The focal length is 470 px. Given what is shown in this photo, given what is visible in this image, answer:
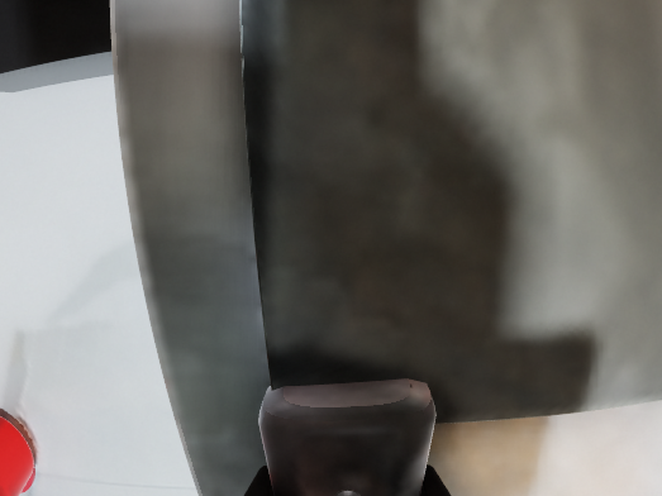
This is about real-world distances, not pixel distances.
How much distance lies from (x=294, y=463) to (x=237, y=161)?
0.202 ft

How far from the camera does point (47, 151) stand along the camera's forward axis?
866mm

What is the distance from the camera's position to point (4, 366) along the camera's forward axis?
3.247 ft

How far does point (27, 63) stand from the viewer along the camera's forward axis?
0.585 meters

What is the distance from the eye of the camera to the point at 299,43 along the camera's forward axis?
0.245 feet

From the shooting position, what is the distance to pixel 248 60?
0.076m

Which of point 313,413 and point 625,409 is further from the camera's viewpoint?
point 625,409

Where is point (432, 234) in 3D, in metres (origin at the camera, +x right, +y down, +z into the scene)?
(0.018, -0.002, 0.082)

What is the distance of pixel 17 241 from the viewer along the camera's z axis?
2.994ft

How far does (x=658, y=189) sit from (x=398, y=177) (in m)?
0.056

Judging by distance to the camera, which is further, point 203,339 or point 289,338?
point 203,339

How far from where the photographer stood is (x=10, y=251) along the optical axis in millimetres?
918

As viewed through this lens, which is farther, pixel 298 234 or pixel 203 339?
pixel 203 339

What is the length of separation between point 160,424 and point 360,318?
1.086m

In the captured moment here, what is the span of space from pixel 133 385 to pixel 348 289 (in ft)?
3.462

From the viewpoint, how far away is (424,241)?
0.270 ft

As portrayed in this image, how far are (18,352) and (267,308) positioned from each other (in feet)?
3.937

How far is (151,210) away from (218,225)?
1.6 cm

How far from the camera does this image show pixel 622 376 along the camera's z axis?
9.2cm

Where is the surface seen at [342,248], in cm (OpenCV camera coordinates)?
(0.2, 0.0, 8.2)

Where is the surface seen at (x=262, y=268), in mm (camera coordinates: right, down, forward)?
(-12, 4, 83)
